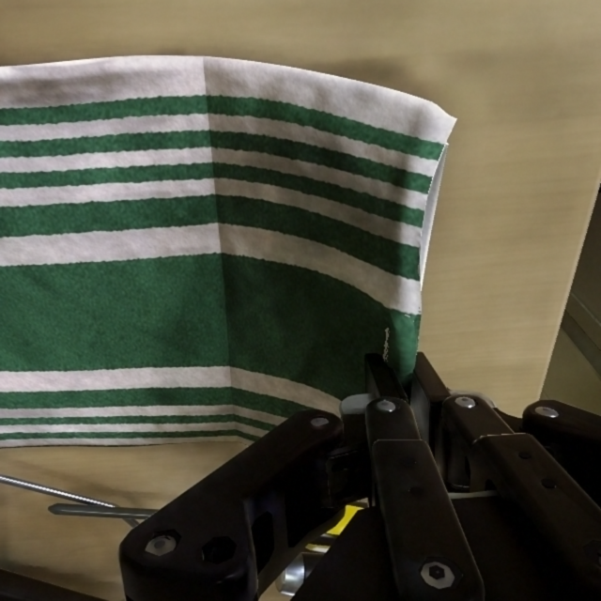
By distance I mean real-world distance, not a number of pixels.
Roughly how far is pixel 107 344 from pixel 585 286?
92.7 centimetres

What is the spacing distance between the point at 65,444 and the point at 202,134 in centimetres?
17.9

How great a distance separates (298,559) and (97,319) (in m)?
0.198

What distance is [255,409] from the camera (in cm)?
22.5

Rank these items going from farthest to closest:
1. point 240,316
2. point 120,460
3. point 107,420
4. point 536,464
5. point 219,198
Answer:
1. point 120,460
2. point 107,420
3. point 240,316
4. point 219,198
5. point 536,464

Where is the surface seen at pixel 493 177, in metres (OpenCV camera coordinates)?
(0.072, -0.046, 0.181)

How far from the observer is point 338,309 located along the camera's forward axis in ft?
0.565

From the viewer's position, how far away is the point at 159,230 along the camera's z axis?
184 mm

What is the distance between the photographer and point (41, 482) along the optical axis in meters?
0.273

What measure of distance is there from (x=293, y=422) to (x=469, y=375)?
0.480ft

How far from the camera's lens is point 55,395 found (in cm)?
23.0

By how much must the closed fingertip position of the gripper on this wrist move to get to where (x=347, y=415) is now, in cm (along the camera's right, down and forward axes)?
(-2.0, 0.4, -3.9)

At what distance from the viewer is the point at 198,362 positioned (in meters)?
0.217

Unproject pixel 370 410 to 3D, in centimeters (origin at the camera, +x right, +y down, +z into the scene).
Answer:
(1.7, 2.8, 12.1)

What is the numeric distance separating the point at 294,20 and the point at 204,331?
0.403 feet

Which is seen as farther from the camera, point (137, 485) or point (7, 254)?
point (137, 485)

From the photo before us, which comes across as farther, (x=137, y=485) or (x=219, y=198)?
(x=137, y=485)

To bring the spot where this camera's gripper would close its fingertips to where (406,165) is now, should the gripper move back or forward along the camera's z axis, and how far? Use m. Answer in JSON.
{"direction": "back", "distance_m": 0.030}

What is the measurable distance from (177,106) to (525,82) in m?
0.117

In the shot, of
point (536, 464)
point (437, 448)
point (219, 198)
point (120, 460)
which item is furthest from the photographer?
point (120, 460)

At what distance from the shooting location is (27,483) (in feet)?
0.810

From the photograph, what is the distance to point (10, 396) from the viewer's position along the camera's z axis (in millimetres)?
229

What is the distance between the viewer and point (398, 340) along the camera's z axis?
0.489 feet

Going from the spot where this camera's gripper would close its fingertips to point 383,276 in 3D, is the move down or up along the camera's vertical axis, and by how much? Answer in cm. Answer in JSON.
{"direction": "up", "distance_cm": 3.5}

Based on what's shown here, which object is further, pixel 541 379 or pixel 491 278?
pixel 541 379

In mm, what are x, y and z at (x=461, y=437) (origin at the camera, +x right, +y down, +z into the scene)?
(37, 31, 111)

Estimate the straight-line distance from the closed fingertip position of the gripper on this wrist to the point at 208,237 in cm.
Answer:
8.6
